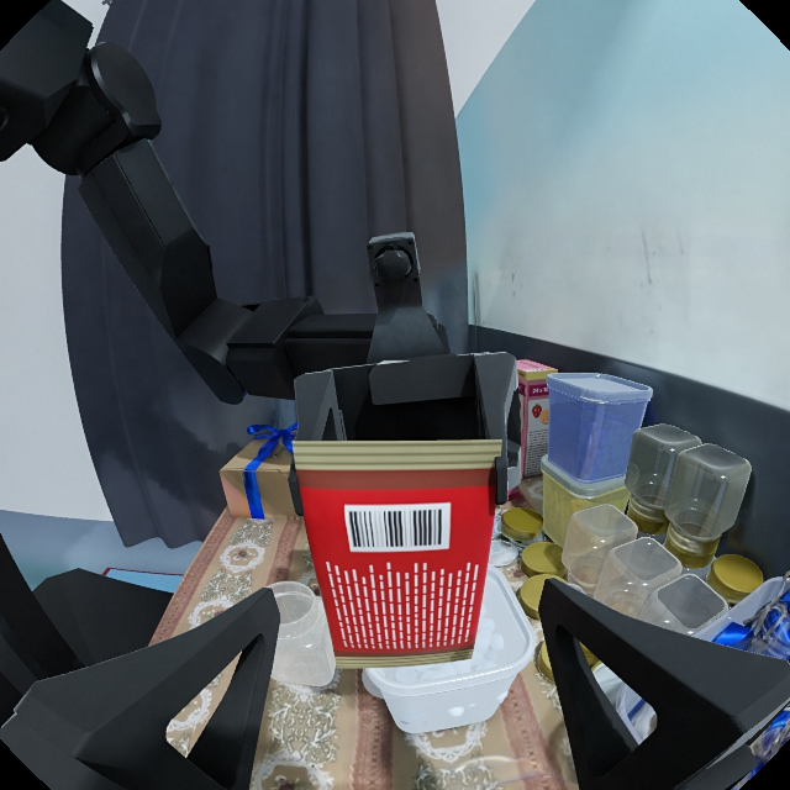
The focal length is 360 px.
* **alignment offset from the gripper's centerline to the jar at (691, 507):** right by 24.4cm; down by 6.1cm
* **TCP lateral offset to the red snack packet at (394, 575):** left by 0.5cm
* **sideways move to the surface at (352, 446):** left by 1.8cm
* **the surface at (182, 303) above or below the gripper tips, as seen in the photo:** above
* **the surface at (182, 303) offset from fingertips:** left by 25.5cm; up by 10.4cm; forward by 29.4cm
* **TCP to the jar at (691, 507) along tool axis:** 12.0cm
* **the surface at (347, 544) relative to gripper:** left by 2.0cm; up by 0.8cm; forward by 2.0cm
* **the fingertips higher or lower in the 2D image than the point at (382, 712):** higher
